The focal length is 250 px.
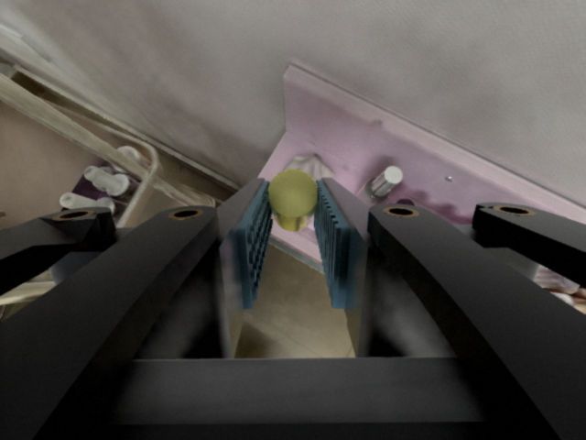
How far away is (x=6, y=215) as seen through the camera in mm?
383

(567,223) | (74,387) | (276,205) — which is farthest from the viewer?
(276,205)

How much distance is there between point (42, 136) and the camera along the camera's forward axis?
408 millimetres

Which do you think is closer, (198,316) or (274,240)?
(198,316)

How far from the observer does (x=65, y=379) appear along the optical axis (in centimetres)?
1.5

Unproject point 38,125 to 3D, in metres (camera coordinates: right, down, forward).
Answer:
(-0.421, -0.157, 0.412)

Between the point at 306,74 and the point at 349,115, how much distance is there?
0.05 metres

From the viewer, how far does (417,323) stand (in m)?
0.05

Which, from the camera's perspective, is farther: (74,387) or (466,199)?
(466,199)

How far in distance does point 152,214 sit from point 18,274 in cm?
70.2

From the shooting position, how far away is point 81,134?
0.24 m

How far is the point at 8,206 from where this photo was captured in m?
0.39

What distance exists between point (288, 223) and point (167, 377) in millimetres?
88

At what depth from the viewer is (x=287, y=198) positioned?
0.322 ft

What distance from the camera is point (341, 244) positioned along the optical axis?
0.183 ft

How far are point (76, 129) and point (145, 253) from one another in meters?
0.29

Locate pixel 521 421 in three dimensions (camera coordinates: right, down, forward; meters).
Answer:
(0.013, 0.011, 0.014)

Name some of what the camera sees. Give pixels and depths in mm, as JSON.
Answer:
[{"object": "white bottle", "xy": [113, 185], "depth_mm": 325}]
